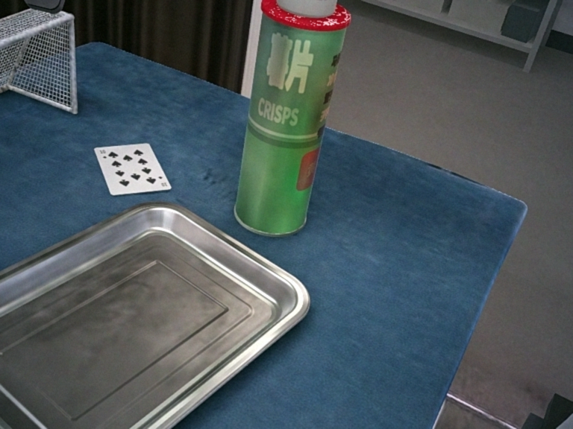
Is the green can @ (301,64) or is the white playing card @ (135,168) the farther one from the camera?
The white playing card
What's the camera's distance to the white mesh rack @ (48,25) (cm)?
64.2 cm
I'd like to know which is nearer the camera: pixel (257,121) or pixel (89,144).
Pixel (257,121)
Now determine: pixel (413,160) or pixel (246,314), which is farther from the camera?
Pixel (413,160)
